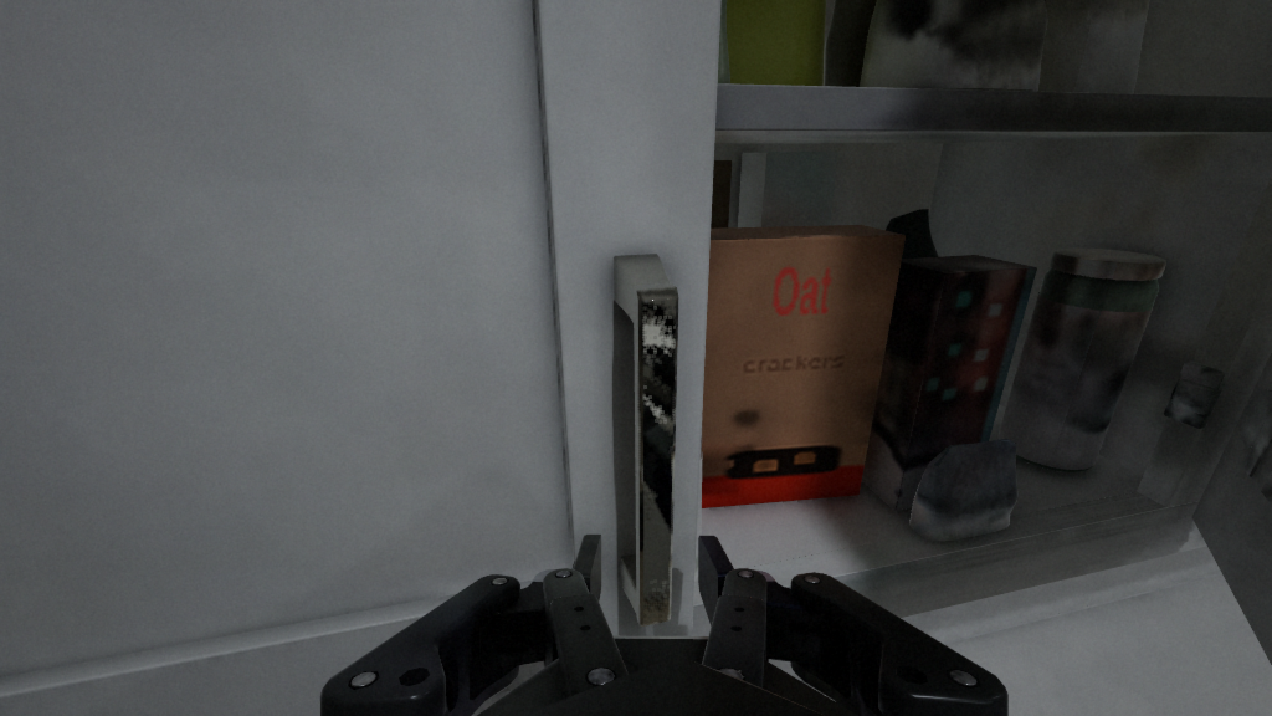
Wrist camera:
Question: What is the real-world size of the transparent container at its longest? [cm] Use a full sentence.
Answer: The length of the transparent container is about 17 cm.

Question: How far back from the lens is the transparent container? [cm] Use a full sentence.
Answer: In camera coordinates, the transparent container has a depth of 34 cm.

